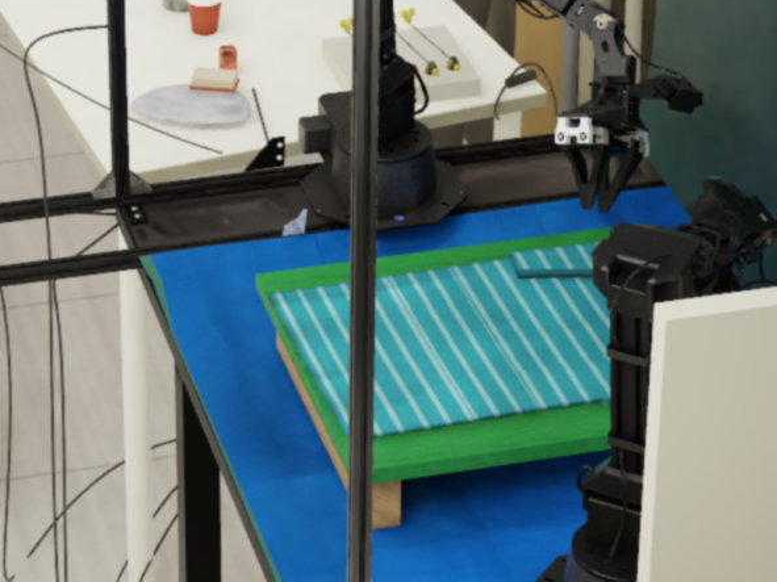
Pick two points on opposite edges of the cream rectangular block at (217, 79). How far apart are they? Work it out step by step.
Real span: about 6.8 cm
Edges: (190, 78), (239, 81)
Apparent span = sqrt((239 - 190)^2 + (81 - 78)^2) = 49 px
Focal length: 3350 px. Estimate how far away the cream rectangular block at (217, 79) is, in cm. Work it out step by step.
Distance from the camera = focal length * real span / apparent span = 3350 * 6.8 / 49 = 464.9 cm
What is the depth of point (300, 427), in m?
3.912
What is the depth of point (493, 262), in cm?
404.6
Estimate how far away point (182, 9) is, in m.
4.912
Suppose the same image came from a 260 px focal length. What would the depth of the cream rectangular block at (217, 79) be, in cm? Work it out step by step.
Distance from the camera = focal length * real span / apparent span = 260 * 6.8 / 49 = 36.1 cm
